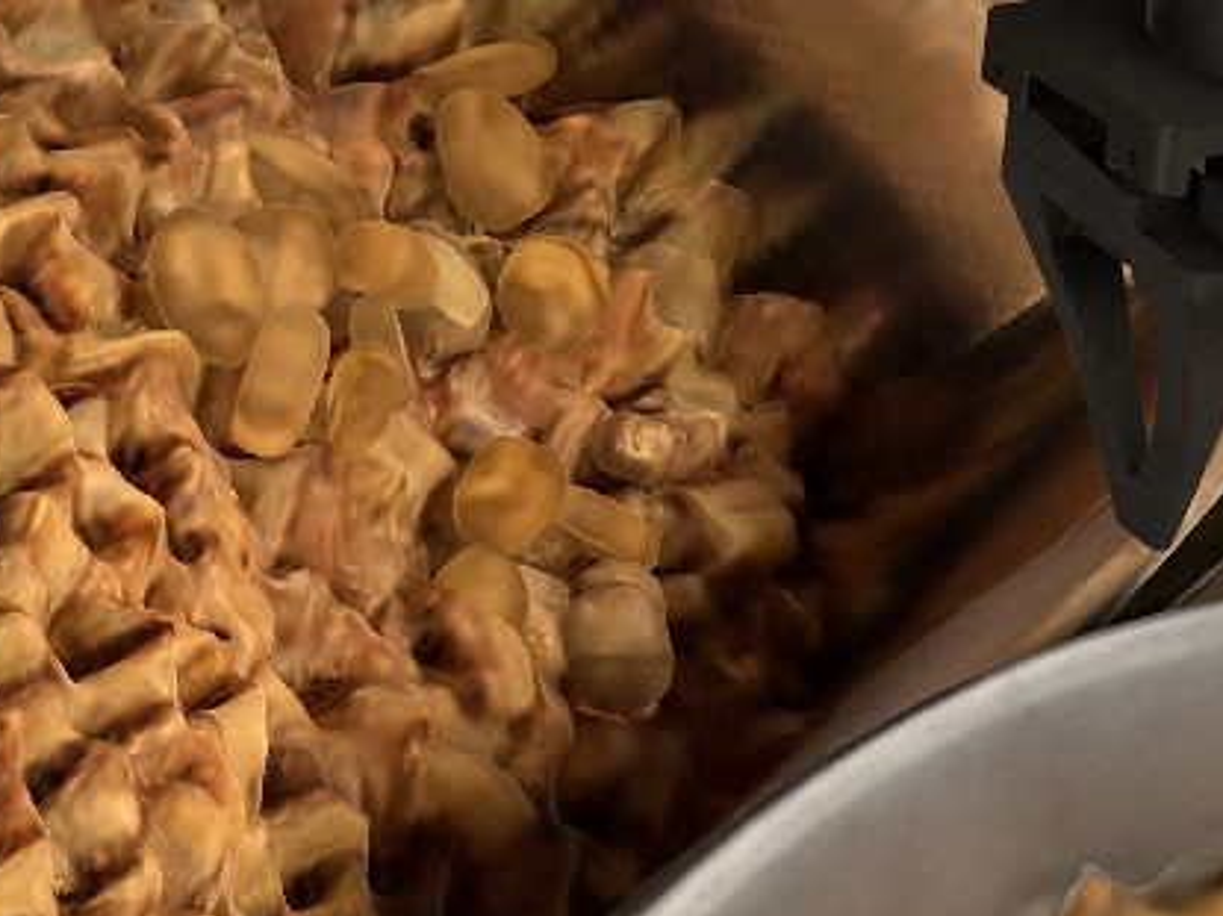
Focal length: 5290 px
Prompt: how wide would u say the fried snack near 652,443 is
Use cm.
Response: 2.0 cm

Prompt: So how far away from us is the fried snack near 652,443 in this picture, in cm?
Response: 119.5 cm

